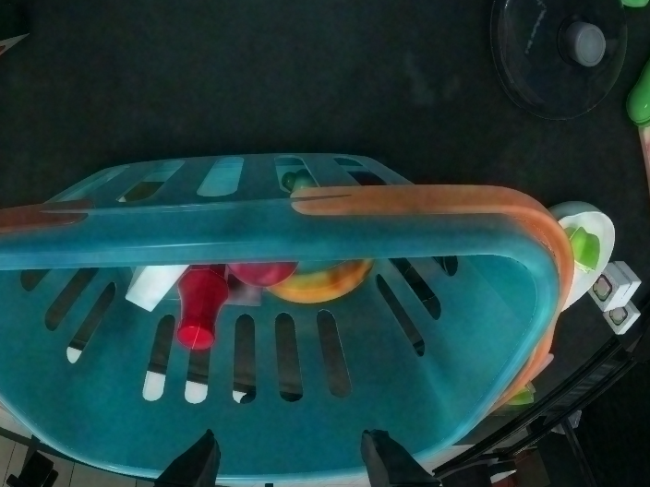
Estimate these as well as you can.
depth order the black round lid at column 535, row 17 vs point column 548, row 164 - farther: Point column 548, row 164
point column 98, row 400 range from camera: 189mm
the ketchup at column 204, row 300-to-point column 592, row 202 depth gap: 75mm
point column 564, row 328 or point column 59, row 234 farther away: Point column 564, row 328
